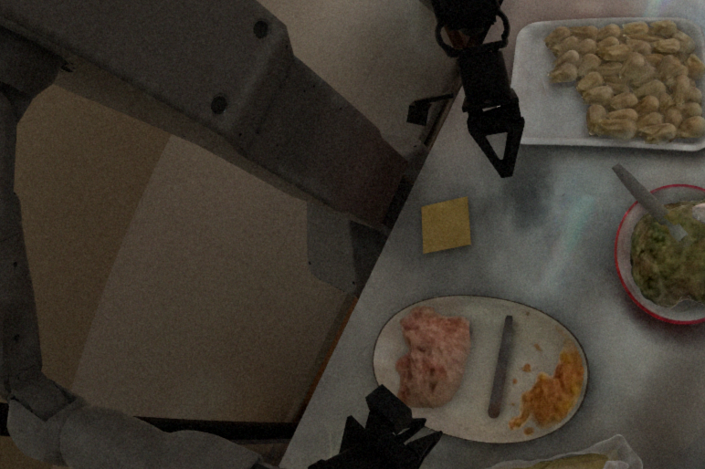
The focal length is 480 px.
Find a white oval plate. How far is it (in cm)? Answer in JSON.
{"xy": [541, 344], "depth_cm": 60.0}
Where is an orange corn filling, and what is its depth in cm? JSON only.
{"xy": [565, 380], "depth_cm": 55.7}
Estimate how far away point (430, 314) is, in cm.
68.6
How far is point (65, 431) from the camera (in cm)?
50.1
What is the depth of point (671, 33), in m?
0.553
